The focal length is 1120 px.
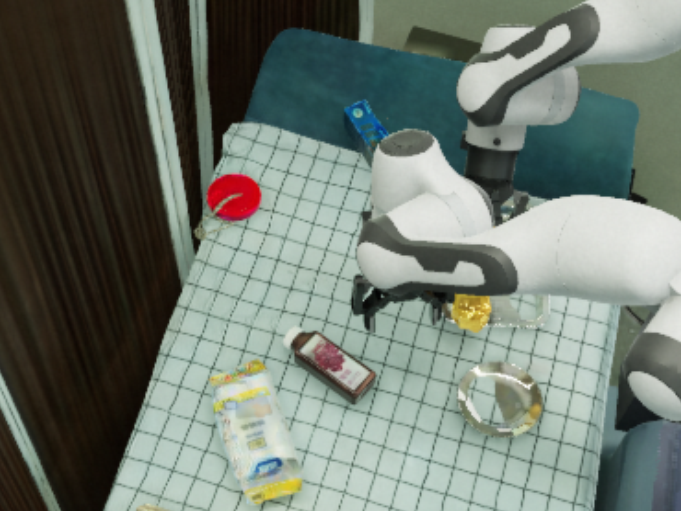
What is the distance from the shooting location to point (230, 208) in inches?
75.34

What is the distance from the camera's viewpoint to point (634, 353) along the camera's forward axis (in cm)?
109.2

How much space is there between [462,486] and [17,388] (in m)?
0.672

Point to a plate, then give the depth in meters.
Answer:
(514, 386), 1.763 meters

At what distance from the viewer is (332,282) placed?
185.8cm

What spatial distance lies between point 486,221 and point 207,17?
3.304 feet

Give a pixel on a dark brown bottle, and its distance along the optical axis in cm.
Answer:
(343, 383), 171.4 cm

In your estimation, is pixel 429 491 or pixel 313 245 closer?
pixel 429 491

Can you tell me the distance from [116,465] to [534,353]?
0.836 m

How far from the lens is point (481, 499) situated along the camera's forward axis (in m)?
1.656

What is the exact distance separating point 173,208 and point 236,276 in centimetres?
15.8

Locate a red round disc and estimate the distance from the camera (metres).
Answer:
(247, 193), 1.932 metres

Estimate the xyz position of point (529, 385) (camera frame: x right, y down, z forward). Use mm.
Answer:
(296, 204, 1759)

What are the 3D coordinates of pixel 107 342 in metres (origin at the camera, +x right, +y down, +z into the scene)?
(-0.384, 0.144, 1.830)

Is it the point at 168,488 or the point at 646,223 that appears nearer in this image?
the point at 646,223

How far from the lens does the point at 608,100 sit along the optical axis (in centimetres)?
210.6

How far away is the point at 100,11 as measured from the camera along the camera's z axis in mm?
1427

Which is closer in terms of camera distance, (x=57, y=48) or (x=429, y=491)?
(x=57, y=48)

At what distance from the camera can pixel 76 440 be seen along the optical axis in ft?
6.139

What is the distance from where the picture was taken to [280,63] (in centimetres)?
212.4
